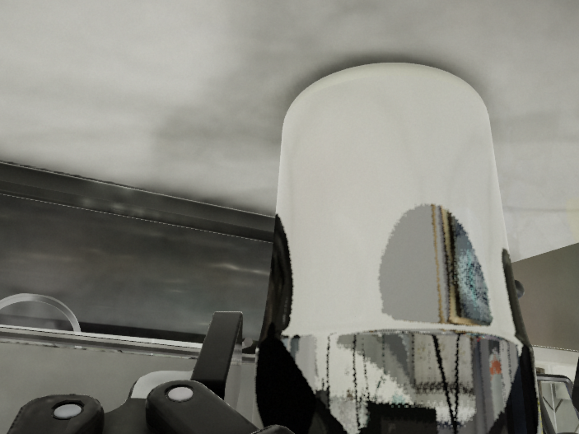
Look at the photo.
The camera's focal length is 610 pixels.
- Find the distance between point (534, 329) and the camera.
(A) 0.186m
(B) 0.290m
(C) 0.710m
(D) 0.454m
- C
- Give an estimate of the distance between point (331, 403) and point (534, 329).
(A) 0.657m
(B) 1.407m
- A
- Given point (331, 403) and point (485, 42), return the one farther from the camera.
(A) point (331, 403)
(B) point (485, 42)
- B
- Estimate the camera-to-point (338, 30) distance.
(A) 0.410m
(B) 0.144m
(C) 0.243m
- B
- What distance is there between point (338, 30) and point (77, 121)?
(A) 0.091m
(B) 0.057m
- A
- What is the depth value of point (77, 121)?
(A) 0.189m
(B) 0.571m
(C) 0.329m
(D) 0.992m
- A
